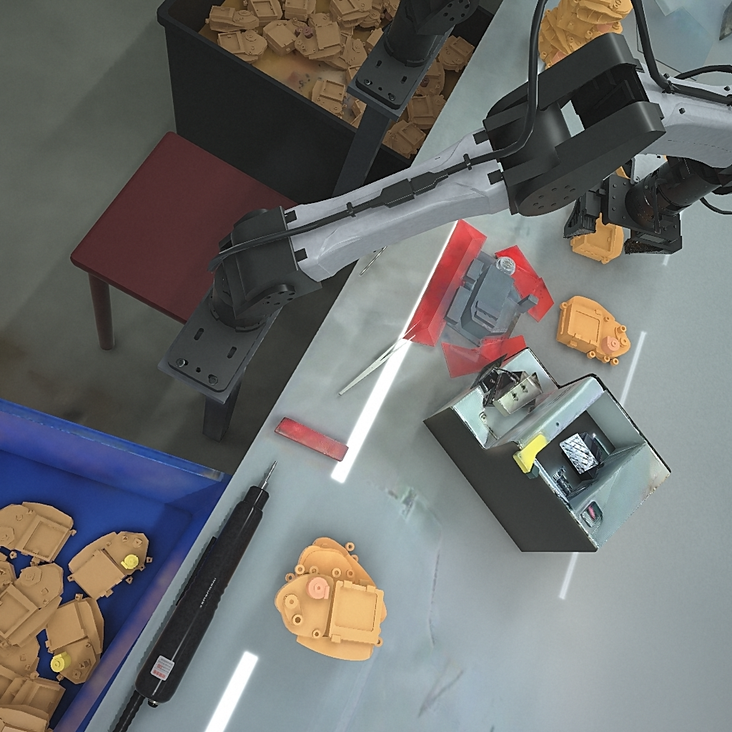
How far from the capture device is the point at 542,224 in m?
0.852

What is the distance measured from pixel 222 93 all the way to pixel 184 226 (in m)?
0.399

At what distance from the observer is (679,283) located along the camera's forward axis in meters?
0.887

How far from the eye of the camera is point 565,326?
0.788 meters

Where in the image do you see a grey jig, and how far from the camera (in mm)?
[491,286], 756 mm

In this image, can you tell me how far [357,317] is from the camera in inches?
29.00

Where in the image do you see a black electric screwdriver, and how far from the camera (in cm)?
(194, 595), 57.4 cm

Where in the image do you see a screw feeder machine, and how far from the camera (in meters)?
[527,472], 0.580 meters

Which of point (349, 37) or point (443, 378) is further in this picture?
point (349, 37)

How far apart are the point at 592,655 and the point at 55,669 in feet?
2.117

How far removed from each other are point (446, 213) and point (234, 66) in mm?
820

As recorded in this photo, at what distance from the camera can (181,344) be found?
656mm

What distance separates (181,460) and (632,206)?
1.990 ft

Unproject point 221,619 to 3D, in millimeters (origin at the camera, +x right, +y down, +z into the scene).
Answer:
(-142, 249, 604)

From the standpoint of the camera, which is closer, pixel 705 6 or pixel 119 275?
pixel 119 275

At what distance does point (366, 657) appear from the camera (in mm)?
552

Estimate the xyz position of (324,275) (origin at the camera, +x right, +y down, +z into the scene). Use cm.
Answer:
(-3.9, -8.7, 59.0)

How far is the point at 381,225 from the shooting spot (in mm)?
544

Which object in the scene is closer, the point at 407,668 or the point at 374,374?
the point at 407,668

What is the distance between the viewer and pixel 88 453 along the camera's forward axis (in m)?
0.723

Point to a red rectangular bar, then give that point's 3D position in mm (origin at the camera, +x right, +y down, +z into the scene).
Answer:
(291, 432), at (-81, 73, 669)
